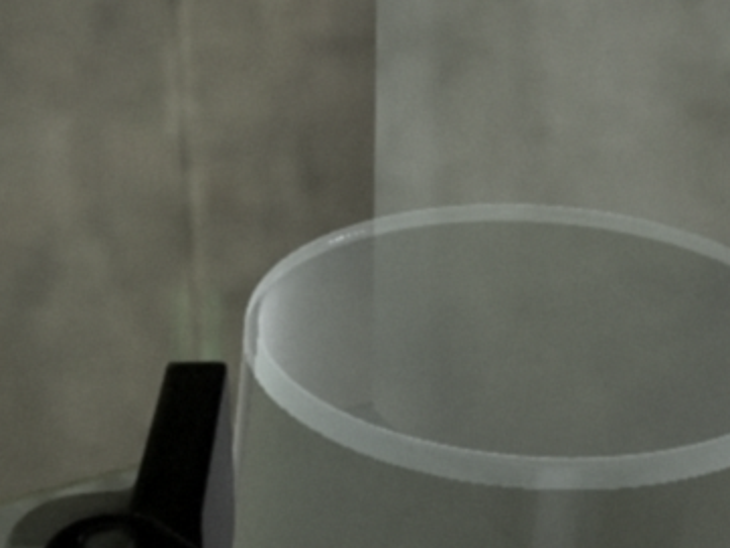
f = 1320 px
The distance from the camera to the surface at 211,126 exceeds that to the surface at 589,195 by 0.051 meters.
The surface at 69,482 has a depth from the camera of 0.316 meters.
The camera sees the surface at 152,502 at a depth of 0.123 meters.
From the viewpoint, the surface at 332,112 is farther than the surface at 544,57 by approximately 0.060 meters.
